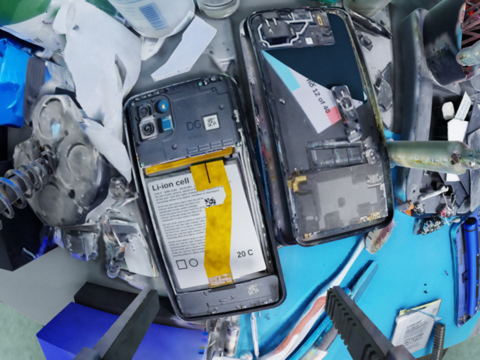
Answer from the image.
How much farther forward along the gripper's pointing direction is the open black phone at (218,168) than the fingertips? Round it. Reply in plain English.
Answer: Along the gripper's pointing direction, the open black phone at (218,168) lies ahead of the fingertips by 5 cm.
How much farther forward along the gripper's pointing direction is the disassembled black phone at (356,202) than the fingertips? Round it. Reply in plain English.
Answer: Along the gripper's pointing direction, the disassembled black phone at (356,202) lies ahead of the fingertips by 5 cm.
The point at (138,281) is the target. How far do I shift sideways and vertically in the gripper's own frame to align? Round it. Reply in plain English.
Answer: The sideways and vertical offset from the gripper's axis to the point at (138,281) is 9 cm left and 3 cm down.
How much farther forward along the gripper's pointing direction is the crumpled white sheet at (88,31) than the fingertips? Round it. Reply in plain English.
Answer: Along the gripper's pointing direction, the crumpled white sheet at (88,31) lies ahead of the fingertips by 2 cm.
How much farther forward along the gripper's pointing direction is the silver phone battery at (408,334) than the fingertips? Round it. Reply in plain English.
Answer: Along the gripper's pointing direction, the silver phone battery at (408,334) lies ahead of the fingertips by 8 cm.
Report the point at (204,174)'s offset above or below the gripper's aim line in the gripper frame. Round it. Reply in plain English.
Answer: In the gripper frame, the vertical correction needed to align with the point at (204,174) is 6 cm up.
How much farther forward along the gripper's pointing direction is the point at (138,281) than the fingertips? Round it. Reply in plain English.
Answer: Along the gripper's pointing direction, the point at (138,281) lies ahead of the fingertips by 8 cm.
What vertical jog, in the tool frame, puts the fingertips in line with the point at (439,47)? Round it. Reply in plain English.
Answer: The up/down move of the end effector in its own frame that lines it up with the point at (439,47) is 15 cm up.
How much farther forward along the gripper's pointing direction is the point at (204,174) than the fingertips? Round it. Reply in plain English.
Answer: Along the gripper's pointing direction, the point at (204,174) lies ahead of the fingertips by 5 cm.
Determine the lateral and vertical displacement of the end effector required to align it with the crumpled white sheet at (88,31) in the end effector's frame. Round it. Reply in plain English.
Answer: Aiming the tool tip at the crumpled white sheet at (88,31) without moving forward requires 10 cm left and 16 cm up.
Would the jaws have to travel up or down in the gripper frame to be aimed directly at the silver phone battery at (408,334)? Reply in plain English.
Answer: In the end effector's frame, pointing straight at the silver phone battery at (408,334) requires the gripper to move down.
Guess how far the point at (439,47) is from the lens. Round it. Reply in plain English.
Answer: The point at (439,47) lies at roughly 12 cm from the camera.
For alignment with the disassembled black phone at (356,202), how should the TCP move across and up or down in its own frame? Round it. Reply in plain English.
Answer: The sideways and vertical offset from the gripper's axis to the disassembled black phone at (356,202) is 8 cm right and 4 cm up.
